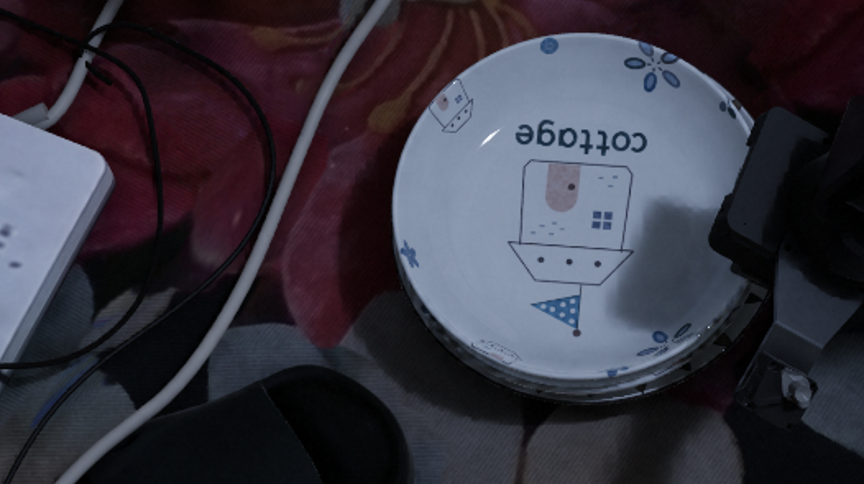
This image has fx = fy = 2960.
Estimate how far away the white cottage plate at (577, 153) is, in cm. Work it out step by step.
Actual size ≈ 17.9 cm
Edges: (569, 380), (573, 32)
Size in the image = √((573 − 569)² + (380 − 32)²) = 348 px
Depth = focal length × actual size / size in the image = 2960 × 17.9 / 348 = 152.3 cm
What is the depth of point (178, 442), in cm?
142.5
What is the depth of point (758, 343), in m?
1.475
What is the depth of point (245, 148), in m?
1.539
